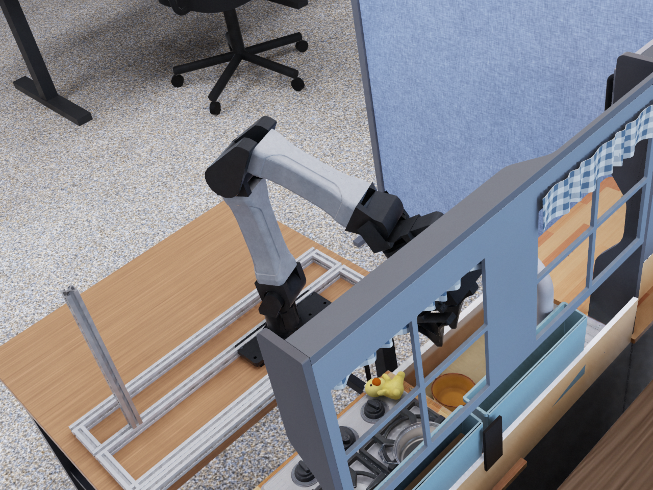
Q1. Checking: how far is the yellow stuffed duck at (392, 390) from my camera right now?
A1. 1.31 m

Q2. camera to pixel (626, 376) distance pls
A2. 1.44 m

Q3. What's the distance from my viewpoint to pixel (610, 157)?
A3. 1.00 m

